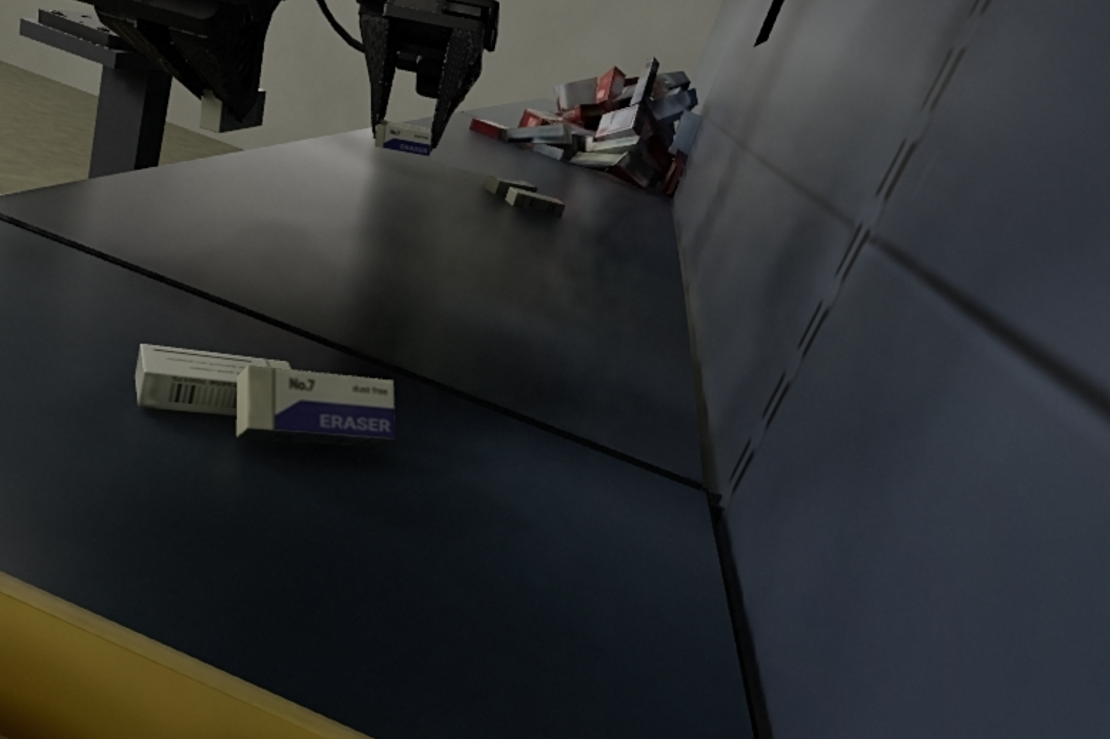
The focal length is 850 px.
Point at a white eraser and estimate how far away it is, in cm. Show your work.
Location: (343, 413)
Edge pixels: (237, 401), (395, 411)
Size in pixels = √((395 - 237)² + (411 - 401)²) = 158 px
Actual size ≈ 4.3 cm
Distance from the camera = focal length × actual size / size in pixels = 850 × 4.3 / 158 = 23.1 cm
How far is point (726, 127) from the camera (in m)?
0.709
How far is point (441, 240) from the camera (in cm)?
48.1
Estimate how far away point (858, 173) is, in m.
0.278
